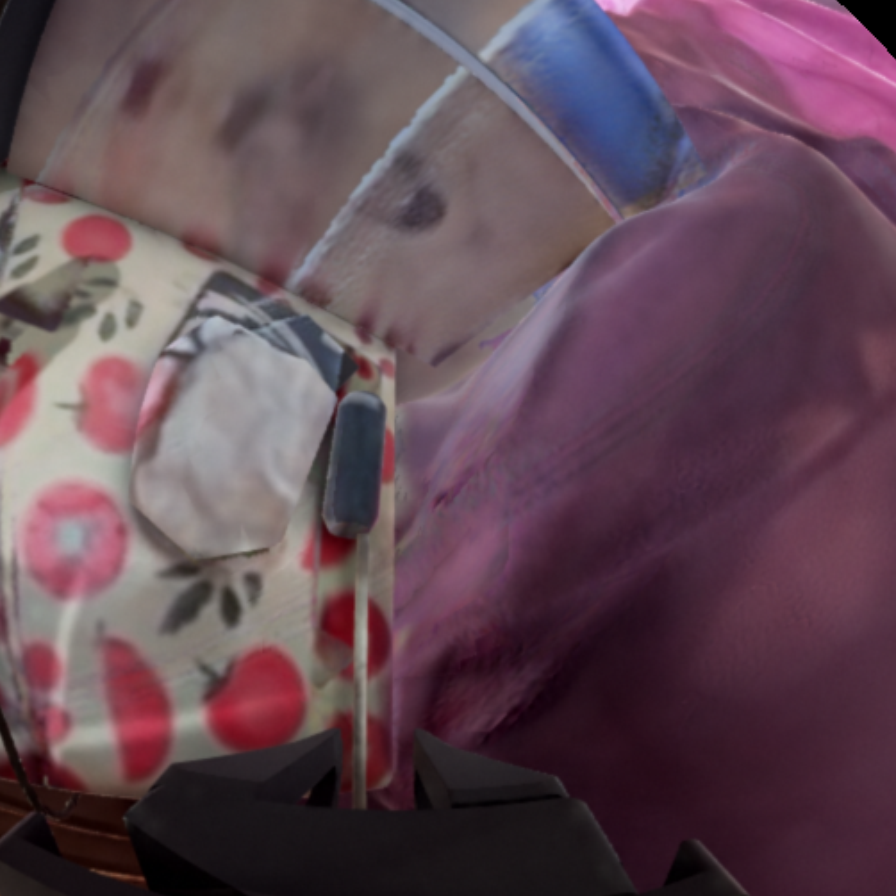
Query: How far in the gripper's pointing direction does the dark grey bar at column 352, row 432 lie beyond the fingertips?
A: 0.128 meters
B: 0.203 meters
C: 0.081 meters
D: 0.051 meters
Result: D
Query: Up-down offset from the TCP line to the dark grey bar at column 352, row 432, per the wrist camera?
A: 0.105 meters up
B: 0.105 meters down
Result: A
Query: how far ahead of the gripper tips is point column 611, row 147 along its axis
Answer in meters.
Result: 0.010 meters.
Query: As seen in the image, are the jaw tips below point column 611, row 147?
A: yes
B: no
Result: A
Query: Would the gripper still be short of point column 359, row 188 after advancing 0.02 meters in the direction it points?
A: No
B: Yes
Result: B
